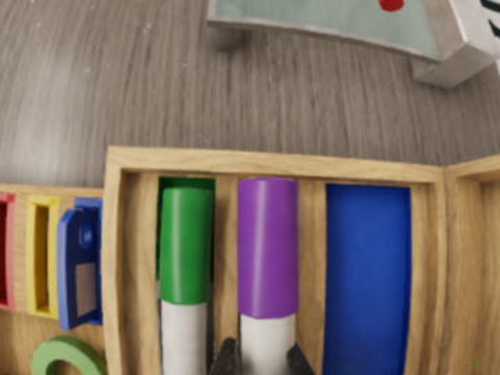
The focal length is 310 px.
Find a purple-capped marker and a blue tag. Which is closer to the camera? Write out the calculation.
Purple-capped marker: pixel (264, 328), depth ~ 8.0 cm
Blue tag: pixel (71, 277), depth ~ 11.9 cm
Compare the depths: 8.0 < 11.9
Closer to the camera: purple-capped marker
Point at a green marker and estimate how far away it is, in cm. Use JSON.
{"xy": [184, 325], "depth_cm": 9.4}
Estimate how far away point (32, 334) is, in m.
0.14
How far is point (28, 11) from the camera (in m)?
0.17
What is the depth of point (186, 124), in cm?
18.7
